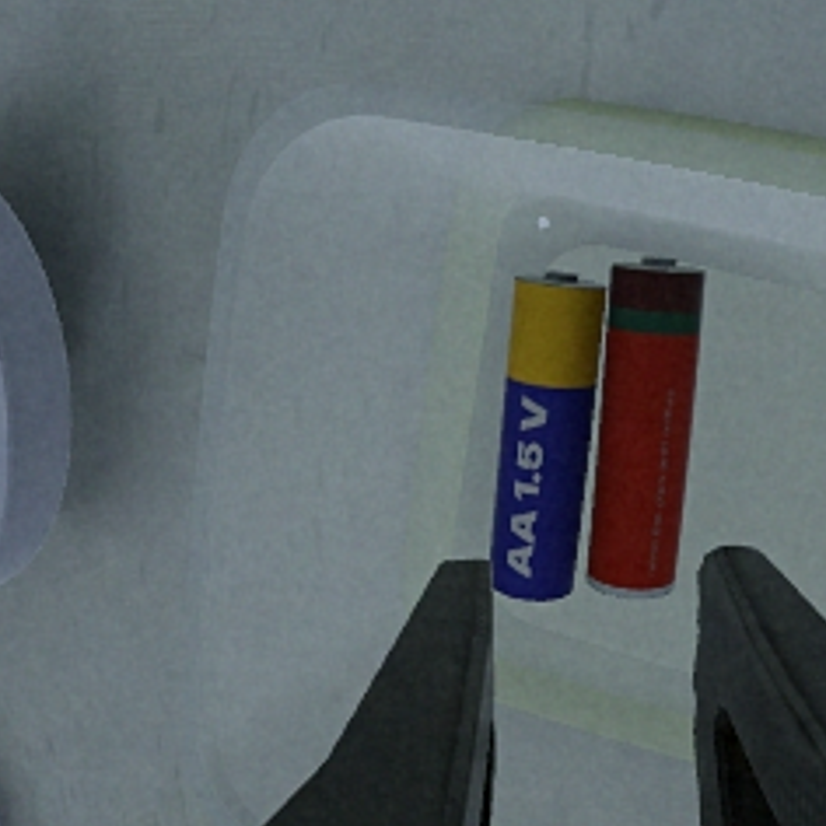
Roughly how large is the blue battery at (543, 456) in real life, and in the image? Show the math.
Real span ≈ 5.0 cm
Opposite edges: (529, 601), (562, 273)
Span in pixels = sqrt((562 - 529)^2 + (601 - 273)^2) = 330 px
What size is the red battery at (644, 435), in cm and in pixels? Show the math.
Real span ≈ 5.0 cm
Opposite edges: (632, 597), (659, 256)
Span in pixels = sqrt((659 - 632)^2 + (597 - 256)^2) = 342 px
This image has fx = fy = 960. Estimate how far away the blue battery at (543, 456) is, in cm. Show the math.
Depth = focal length * real span / span in pixels = 960 * 5.0 / 330 = 14.5 cm
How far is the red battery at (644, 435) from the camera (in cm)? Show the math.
Depth = focal length * real span / span in pixels = 960 * 5.0 / 342 = 14.0 cm
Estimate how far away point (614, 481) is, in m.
0.138
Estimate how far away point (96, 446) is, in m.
0.199
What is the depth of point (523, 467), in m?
0.142
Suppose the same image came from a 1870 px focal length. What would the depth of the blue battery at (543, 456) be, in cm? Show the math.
Depth = focal length * real span / span in pixels = 1870 * 5.0 / 330 = 28.3 cm
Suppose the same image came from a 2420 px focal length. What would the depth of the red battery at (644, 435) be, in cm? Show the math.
Depth = focal length * real span / span in pixels = 2420 * 5.0 / 342 = 35.4 cm
